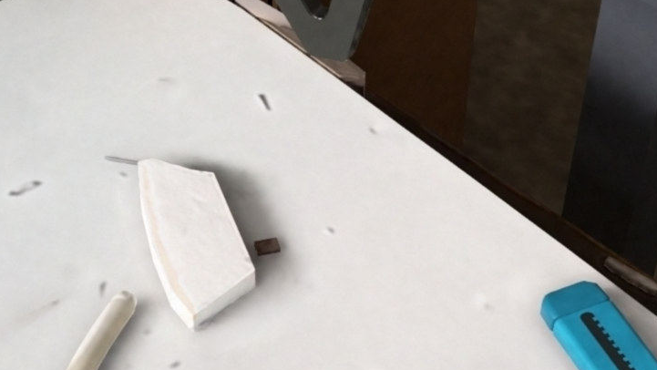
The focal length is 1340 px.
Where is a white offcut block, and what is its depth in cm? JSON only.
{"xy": [185, 198], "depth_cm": 50.9}
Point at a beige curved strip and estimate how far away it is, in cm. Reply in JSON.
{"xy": [89, 364], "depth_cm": 45.5}
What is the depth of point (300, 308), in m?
0.48
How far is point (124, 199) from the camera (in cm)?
52.4
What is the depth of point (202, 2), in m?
0.61
